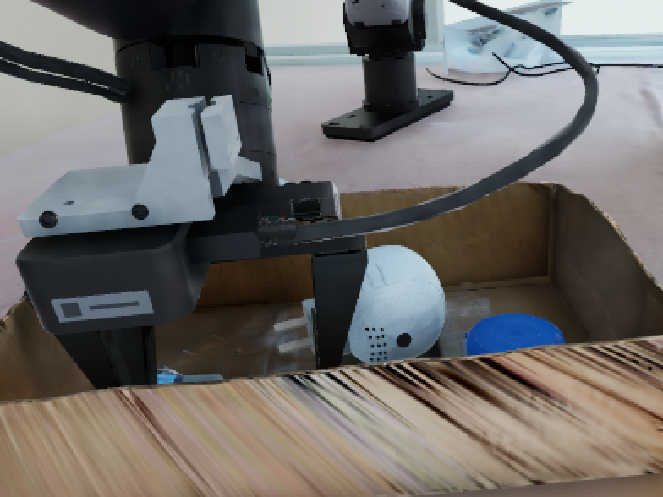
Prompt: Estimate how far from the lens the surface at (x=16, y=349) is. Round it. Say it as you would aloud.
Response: thirty centimetres

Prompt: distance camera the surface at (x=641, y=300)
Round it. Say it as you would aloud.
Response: twenty-six centimetres

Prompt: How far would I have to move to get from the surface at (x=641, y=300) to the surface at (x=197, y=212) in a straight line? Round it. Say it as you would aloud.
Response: eighteen centimetres

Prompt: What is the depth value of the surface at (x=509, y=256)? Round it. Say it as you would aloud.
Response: forty centimetres

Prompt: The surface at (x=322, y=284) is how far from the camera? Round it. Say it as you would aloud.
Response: twenty-five centimetres

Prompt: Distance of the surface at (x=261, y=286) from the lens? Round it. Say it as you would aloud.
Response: forty-one centimetres

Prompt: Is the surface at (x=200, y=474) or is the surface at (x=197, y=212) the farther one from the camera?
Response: the surface at (x=200, y=474)

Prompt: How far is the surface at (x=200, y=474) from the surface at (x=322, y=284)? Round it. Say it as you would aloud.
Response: eight centimetres

